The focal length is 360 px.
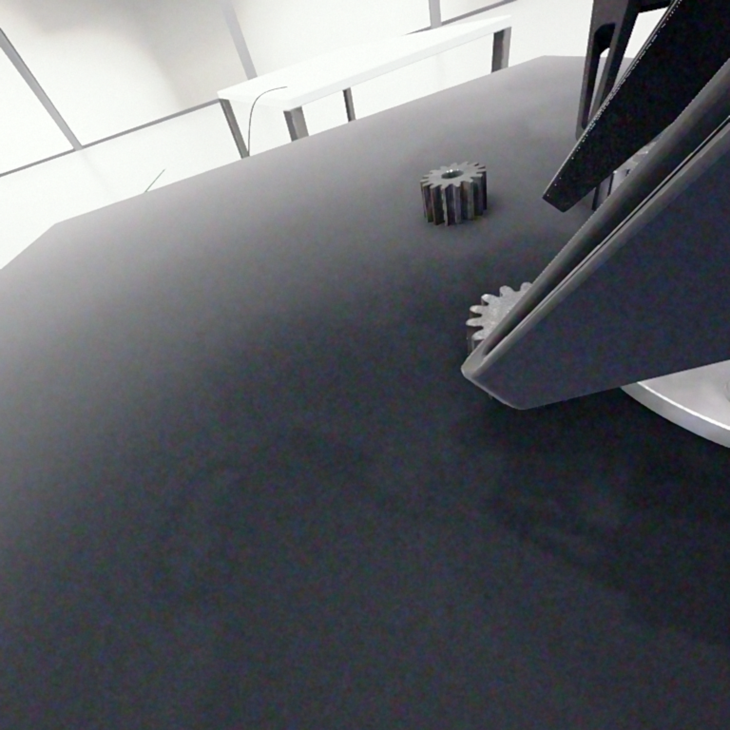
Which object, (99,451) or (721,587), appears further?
(99,451)

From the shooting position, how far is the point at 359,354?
172mm

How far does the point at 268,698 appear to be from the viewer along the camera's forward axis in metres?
0.090

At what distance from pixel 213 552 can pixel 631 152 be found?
0.169m

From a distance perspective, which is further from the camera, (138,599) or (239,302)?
(239,302)

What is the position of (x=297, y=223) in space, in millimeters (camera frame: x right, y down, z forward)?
(-57, -121, 309)

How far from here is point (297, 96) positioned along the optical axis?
3.085 ft

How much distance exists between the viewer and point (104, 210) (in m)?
0.535

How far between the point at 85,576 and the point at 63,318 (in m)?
0.243

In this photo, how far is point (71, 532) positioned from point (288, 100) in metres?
1.101

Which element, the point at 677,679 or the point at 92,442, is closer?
the point at 677,679

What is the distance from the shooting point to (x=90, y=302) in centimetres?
29.7

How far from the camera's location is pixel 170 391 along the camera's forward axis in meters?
0.187

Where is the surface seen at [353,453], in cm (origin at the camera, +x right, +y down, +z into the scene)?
(-0.4, 3.3, 13.4)

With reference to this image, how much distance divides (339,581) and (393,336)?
10.6 cm

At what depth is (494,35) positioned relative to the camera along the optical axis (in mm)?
1093

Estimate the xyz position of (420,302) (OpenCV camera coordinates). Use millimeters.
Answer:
(29, -33, 189)

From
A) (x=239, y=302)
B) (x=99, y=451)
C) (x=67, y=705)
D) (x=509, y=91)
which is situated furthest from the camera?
(x=509, y=91)

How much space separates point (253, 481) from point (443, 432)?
7.3 cm

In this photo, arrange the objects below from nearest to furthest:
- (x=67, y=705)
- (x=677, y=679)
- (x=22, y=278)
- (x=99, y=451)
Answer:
(x=677, y=679), (x=67, y=705), (x=99, y=451), (x=22, y=278)

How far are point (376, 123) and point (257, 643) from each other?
1.913ft

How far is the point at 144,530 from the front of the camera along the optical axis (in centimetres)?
13.2

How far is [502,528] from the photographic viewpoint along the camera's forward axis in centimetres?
10.4
